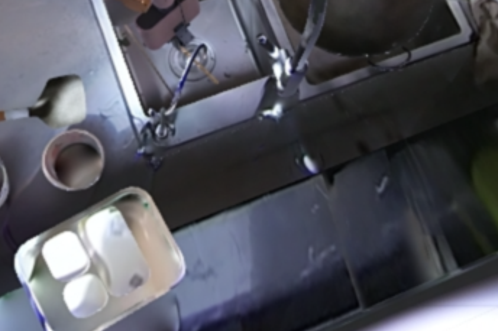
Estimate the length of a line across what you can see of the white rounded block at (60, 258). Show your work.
Actual size ≈ 6.1 cm
Edge pixels: (48, 265), (83, 248)
Size in the image = sqrt((83 - 48)^2 + (265 - 248)^2) = 39 px
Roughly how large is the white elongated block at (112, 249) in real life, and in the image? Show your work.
Actual size ≈ 14.2 cm
Edge pixels: (94, 212), (133, 290)
Size in the image = sqrt((133 - 94)^2 + (290 - 212)^2) = 87 px
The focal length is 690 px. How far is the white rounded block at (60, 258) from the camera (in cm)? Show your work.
Distance from the camera = focal length * actual size / size in the image = 690 * 6.1 / 39 = 107.9 cm
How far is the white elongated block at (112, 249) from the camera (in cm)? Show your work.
Distance from the camera = focal length * actual size / size in the image = 690 * 14.2 / 87 = 112.6 cm
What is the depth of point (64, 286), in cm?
112.9
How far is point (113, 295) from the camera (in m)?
1.101
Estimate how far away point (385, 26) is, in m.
1.551
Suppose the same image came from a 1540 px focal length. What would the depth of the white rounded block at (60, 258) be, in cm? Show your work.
Distance from the camera = focal length * actual size / size in the image = 1540 * 6.1 / 39 = 240.9 cm
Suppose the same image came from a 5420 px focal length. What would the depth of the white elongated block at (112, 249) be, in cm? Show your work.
Distance from the camera = focal length * actual size / size in the image = 5420 * 14.2 / 87 = 884.6 cm
